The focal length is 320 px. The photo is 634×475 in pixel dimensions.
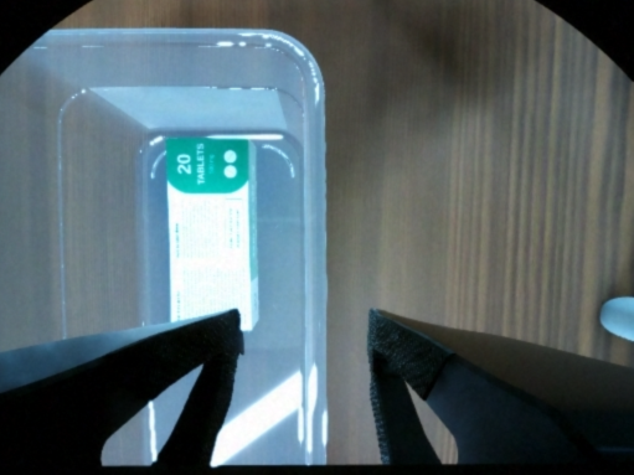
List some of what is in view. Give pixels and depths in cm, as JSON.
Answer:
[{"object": "white box", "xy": [199, 231], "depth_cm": 19.3}]

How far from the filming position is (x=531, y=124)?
0.215 metres

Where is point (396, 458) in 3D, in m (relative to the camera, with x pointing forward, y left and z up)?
(0.065, -0.016, -0.046)

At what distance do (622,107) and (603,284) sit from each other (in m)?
0.121

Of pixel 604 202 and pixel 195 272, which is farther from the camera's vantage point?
pixel 604 202

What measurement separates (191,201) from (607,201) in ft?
0.908

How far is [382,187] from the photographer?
217mm

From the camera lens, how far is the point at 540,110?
21.4cm

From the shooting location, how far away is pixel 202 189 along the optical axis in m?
0.192

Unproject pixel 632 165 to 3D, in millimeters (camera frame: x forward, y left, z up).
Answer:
(216, -215, 49)

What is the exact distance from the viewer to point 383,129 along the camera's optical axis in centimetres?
21.6

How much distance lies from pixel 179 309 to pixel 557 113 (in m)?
0.281

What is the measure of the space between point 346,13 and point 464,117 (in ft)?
0.349

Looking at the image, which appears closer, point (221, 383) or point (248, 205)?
point (221, 383)

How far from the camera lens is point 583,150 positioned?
0.707 ft

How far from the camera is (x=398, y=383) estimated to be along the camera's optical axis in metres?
0.079

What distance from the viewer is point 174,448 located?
0.067 m

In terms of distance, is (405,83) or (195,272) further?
(405,83)
